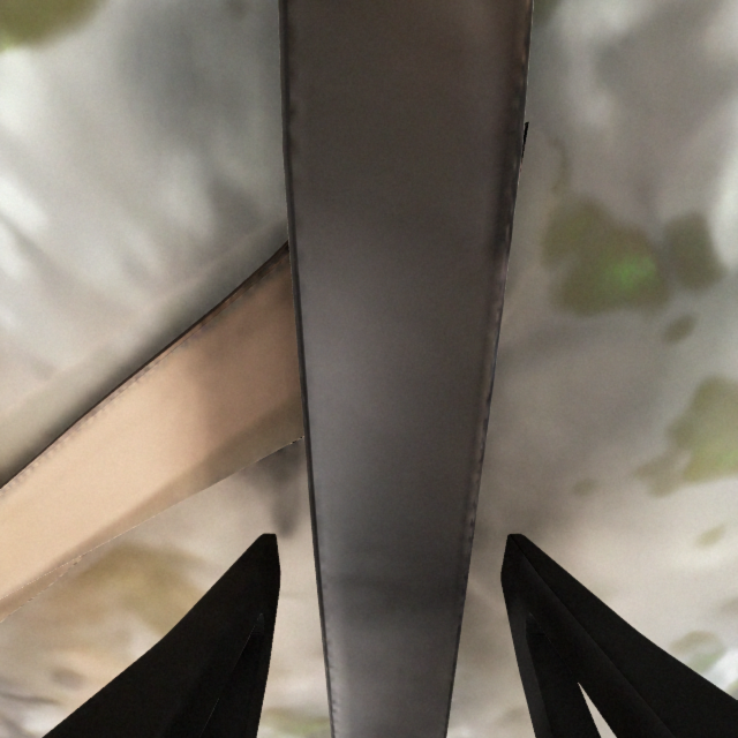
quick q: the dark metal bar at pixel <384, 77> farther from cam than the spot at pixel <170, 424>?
no
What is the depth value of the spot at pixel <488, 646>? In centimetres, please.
Around 11.7 cm.
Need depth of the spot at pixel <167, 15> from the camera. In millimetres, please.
About 61 mm.
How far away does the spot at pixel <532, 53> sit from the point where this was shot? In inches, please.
2.5 in.
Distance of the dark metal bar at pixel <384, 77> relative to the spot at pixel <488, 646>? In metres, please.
Estimated: 0.133 m.
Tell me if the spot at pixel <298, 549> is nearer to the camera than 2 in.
no
